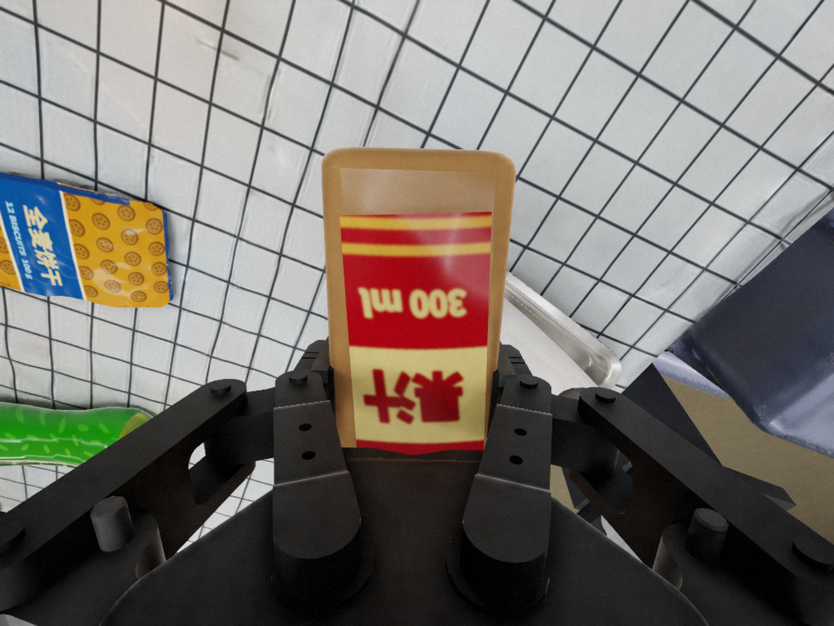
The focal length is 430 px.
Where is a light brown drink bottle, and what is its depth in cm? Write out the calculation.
Position in the image: (427, 332)
Opposite edges: (326, 298), (503, 303)
Apparent span = √((503 − 326)² + (303 − 298)²) = 177 px
Actual span ≈ 4.8 cm
Distance from the camera = focal length × actual span / apparent span = 430 × 4.8 / 177 = 11.7 cm
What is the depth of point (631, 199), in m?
0.341
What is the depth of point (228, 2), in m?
0.272
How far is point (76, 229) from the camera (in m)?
0.335
